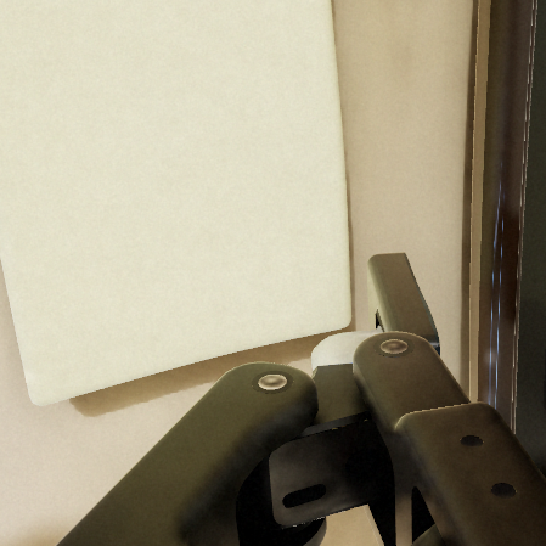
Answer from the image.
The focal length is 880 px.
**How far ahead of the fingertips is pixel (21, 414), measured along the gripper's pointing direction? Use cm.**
0.8 cm

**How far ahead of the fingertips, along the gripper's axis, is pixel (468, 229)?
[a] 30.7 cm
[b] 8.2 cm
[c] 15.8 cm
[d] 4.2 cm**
d

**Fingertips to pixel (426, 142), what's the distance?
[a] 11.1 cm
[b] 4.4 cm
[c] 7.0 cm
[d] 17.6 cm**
b

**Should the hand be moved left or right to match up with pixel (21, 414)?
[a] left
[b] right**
a

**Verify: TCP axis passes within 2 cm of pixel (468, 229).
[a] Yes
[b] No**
a

